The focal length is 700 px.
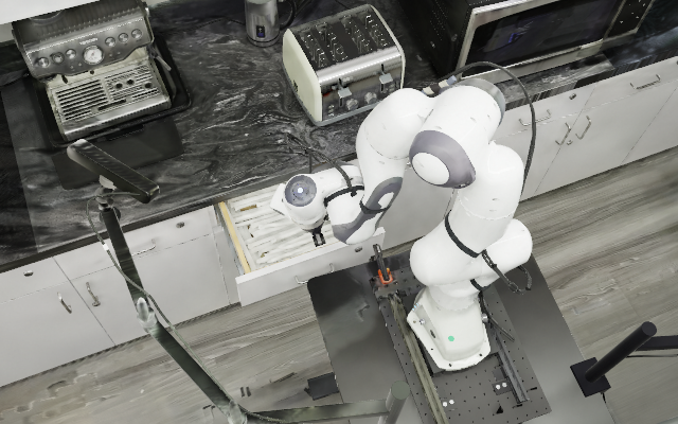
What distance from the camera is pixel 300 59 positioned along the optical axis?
185.3 centimetres

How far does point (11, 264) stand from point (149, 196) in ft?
2.393

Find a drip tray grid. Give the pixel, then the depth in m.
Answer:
(120, 81), 1.905 m

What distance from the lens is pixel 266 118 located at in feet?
6.431

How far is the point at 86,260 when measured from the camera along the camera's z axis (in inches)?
73.30

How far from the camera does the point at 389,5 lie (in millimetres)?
2192

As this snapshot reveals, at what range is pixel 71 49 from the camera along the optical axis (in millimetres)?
1636

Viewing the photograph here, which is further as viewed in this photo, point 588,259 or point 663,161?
point 663,161

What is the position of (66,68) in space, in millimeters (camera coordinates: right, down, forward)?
(-644, -339, 1659)

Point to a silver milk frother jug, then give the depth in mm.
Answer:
(263, 24), 2005 mm

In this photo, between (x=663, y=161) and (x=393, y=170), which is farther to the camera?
(x=663, y=161)

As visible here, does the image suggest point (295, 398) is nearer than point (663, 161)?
Yes

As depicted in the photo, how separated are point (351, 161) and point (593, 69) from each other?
79.3cm

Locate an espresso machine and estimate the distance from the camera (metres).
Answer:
[85,50], 1.649 metres

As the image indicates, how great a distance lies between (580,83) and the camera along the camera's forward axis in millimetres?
2100

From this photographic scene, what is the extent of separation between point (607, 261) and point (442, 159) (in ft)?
6.169

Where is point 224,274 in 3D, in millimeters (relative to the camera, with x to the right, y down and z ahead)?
(-370, 199, 2260)

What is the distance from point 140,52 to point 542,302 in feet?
4.137

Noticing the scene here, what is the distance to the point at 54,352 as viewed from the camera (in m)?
2.255

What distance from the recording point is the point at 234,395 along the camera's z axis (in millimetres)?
2440
